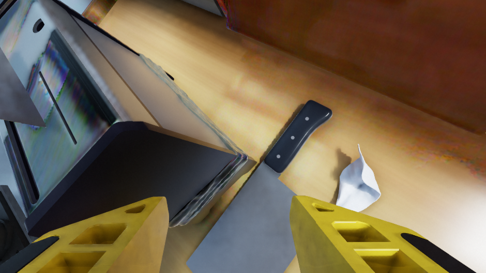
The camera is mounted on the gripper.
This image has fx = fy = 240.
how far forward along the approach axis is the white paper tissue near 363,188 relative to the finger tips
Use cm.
Approx. 12.4 centimetres

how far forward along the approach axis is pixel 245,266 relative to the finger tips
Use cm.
Approx. 9.7 centimetres

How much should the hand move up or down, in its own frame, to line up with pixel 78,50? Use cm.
Up by 4.4 centimetres

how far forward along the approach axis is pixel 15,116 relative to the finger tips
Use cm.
Approx. 2.4 centimetres

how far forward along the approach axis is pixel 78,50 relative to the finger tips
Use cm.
Approx. 9.3 centimetres

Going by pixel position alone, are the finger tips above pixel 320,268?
Yep

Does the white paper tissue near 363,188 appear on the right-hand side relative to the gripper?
Yep

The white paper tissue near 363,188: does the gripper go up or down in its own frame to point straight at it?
Down

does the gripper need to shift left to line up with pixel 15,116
Yep

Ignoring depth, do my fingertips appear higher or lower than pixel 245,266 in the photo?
Higher

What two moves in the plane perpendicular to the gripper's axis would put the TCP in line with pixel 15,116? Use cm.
Left by 9.2 centimetres, up by 2.9 centimetres

